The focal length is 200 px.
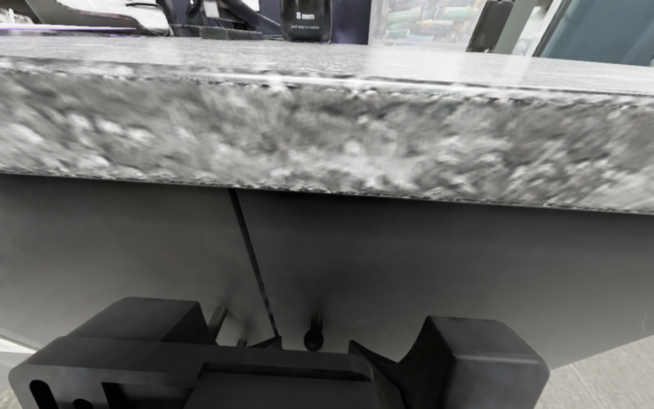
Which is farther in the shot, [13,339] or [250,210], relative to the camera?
[13,339]

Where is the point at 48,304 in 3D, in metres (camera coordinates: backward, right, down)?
(-0.177, -0.244, 0.088)

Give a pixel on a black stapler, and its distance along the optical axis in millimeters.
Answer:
[248,17], 328 millimeters

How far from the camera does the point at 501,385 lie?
0.133 feet

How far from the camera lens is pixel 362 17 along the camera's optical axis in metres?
0.49

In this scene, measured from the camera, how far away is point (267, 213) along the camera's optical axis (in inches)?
3.81

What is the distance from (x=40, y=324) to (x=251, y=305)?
249 millimetres

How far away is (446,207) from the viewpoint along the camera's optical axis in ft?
0.29

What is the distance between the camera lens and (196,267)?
130 mm

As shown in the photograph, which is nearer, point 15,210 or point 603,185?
point 603,185

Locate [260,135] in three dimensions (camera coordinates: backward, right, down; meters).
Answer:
(-0.060, -0.020, -0.020)

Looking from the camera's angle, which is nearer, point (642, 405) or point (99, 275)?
point (99, 275)

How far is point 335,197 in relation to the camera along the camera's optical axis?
0.292ft

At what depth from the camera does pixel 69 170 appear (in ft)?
0.23

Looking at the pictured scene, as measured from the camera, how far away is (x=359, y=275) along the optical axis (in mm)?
126

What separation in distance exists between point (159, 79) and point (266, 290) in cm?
13.1

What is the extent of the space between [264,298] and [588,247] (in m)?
0.20

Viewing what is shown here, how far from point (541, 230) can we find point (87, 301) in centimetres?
31.9
